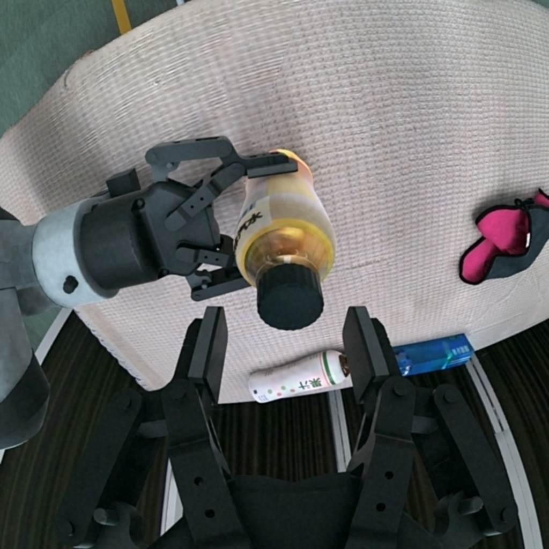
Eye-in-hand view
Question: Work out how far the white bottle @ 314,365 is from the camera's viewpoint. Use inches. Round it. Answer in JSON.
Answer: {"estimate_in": 18}

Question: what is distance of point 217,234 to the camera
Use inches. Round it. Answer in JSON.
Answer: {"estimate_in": 8}

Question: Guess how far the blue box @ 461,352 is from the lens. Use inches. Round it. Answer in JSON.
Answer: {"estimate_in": 17}

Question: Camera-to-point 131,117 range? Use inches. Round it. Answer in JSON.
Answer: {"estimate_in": 9}

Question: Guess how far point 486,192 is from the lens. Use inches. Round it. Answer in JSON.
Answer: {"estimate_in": 11}

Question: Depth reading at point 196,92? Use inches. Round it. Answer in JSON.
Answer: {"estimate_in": 9}

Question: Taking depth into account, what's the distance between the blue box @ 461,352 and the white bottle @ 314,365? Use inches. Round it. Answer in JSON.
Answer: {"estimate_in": 12}

